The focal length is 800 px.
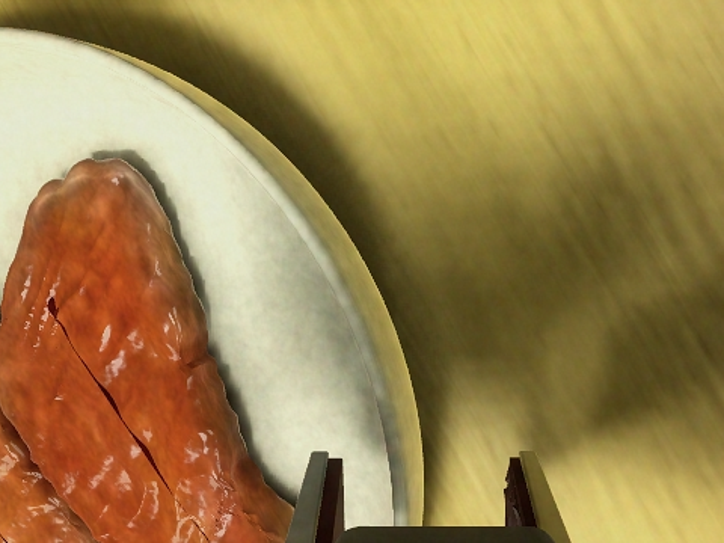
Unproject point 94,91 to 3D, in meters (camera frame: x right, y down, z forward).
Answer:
(-0.067, -0.045, 0.204)

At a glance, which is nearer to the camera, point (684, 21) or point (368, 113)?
point (684, 21)

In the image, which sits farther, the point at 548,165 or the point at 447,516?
the point at 447,516

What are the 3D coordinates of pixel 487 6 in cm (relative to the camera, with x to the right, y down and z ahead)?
(2.8, -5.8, 17.5)

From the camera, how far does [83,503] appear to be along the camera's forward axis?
0.713 ft

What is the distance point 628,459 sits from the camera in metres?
0.181

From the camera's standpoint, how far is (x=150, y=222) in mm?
200

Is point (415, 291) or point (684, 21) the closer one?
point (684, 21)

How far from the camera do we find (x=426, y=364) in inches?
7.71

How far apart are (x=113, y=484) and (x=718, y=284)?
0.156m

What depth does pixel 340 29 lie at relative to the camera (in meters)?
0.189

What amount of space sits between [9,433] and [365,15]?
150 mm

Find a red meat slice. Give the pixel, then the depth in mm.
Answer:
[77,379], 213 mm

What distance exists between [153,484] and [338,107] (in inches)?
4.16

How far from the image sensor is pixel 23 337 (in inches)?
8.60

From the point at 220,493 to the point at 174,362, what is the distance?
1.35 inches

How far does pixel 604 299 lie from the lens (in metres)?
0.176

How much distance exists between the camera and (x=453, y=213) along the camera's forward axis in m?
0.186
